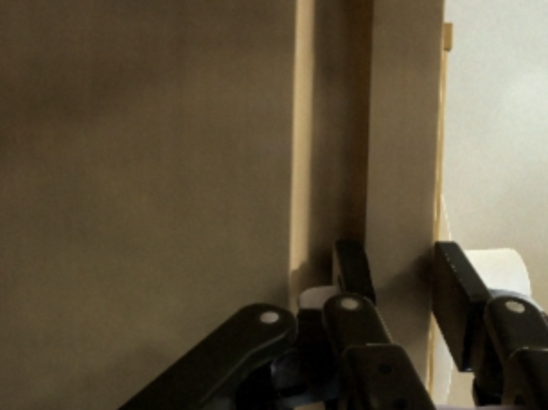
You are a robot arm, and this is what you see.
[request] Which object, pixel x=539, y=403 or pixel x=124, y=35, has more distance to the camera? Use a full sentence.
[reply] Of the two, pixel x=539, y=403 and pixel x=124, y=35, the farther is pixel x=124, y=35.
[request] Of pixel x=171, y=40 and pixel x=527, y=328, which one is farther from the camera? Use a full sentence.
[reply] Between pixel x=527, y=328 and pixel x=171, y=40, the greater distance from the camera belongs to pixel x=171, y=40.
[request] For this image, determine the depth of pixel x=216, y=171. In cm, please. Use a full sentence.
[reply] Measured from the camera, pixel x=216, y=171 is 17 cm away.
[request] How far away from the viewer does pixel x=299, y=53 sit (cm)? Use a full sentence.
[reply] The range from the camera to pixel x=299, y=53 is 16 cm.
